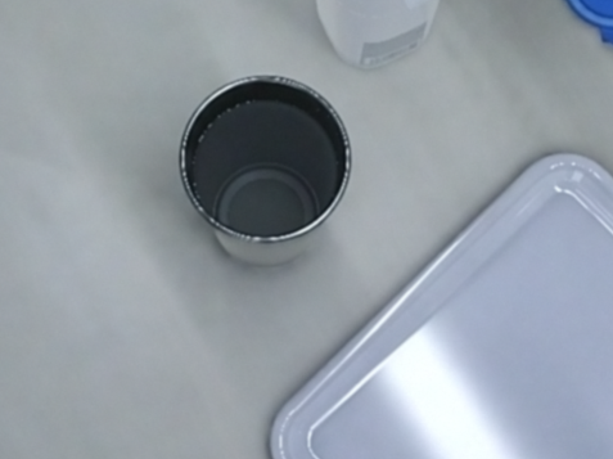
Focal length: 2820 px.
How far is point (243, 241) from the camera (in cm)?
152.5
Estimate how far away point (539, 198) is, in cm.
164.3
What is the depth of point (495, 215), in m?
1.633
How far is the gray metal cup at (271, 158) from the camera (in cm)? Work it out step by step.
True size ≈ 9.1 cm
Endpoints: (208, 222), (327, 103)
Size in pixels = √((327 - 208)² + (222 - 103)²) = 168 px
Depth = focal length · true size / size in pixels = 2820 · 9.1 / 168 = 152.8 cm
